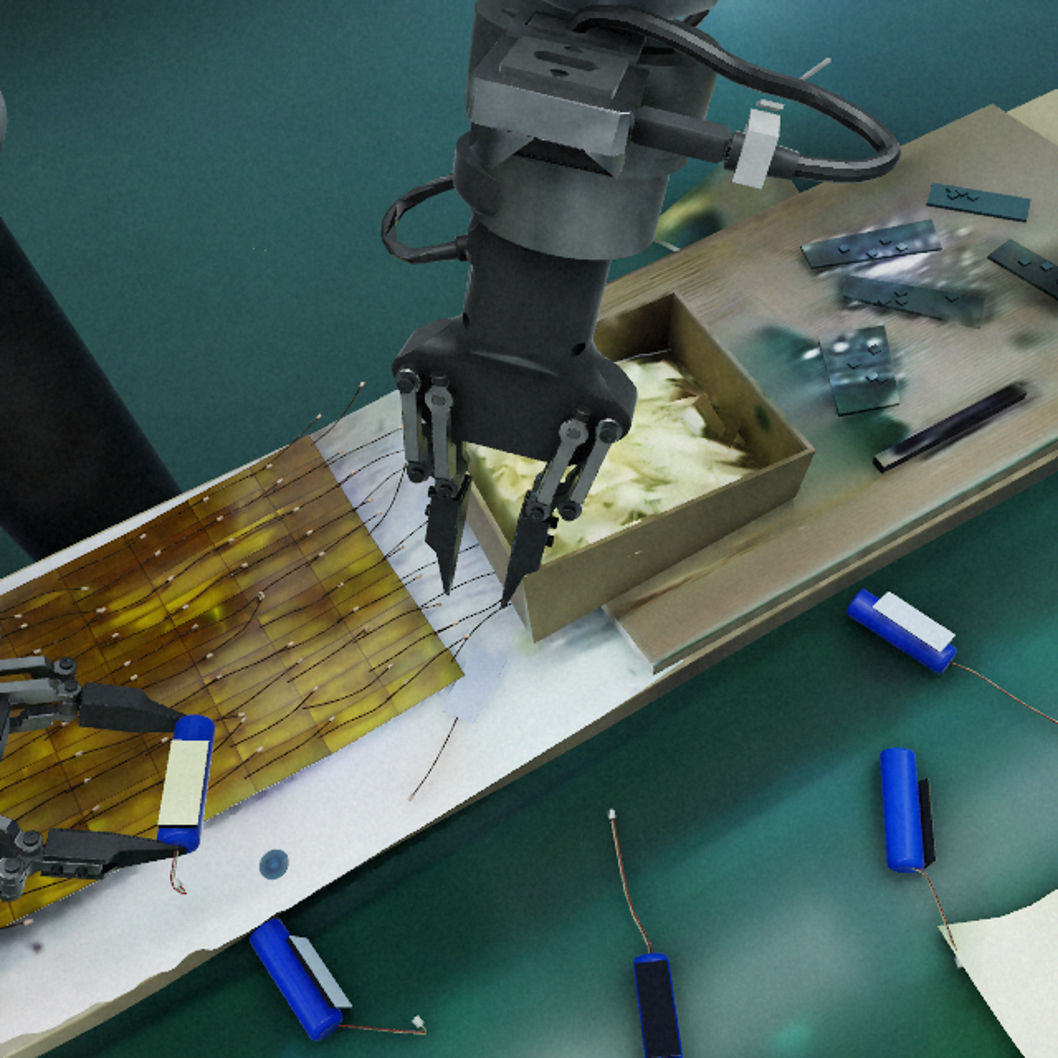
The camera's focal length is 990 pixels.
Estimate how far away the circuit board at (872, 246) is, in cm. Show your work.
Real span ~ 10.5 cm
Edges: (807, 260), (937, 234)
Span in the image = sqrt((937 - 807)**2 + (260 - 234)**2) = 133 px
Distance = focal length * real span / span in the image = 990 * 10.5 / 133 = 78.2 cm
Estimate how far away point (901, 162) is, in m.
0.83
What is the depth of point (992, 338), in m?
0.72
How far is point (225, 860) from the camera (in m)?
0.57
